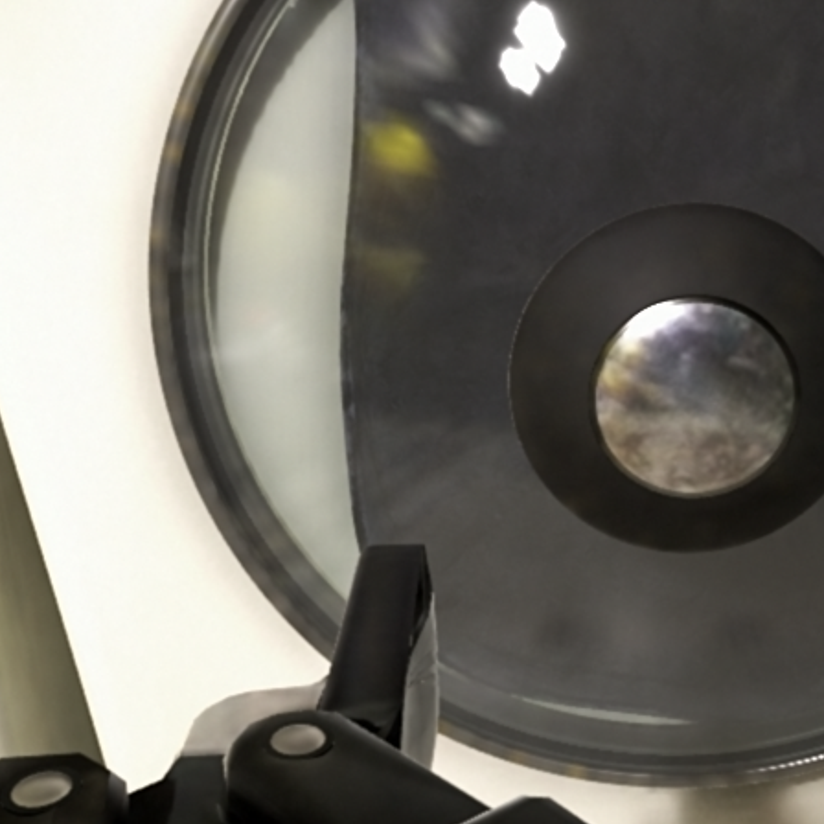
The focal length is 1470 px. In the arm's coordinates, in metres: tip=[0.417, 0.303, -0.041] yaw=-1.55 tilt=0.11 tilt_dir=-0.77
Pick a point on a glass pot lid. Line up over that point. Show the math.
Glass pot lid: at (670, 447)
Going straight down, the gripper lands at: (733, 466)
Offset right in the picture ≈ -0.009 m
Offset up in the picture ≈ 0.003 m
Picture right, in the arm's axes = (cos(yaw), sin(yaw)) = (cos(-1.55), sin(-1.55)) = (0.021, -1.000)
Picture up, in the arm's axes = (-sin(yaw), cos(yaw)) = (1.000, 0.021)
Move = offset right · picture right + offset up · picture up = -0.009 · (0.021, -1.000) + 0.003 · (1.000, 0.021) = (0.003, 0.009) m
Target = tip + move = (0.417, 0.303) + (0.003, 0.009) = (0.420, 0.312) m
Distance to move = √(0.003² + 0.009²) = 0.009 m
Lined up before moving (within 0.02 m)? 0.009 < 0.02, so yes
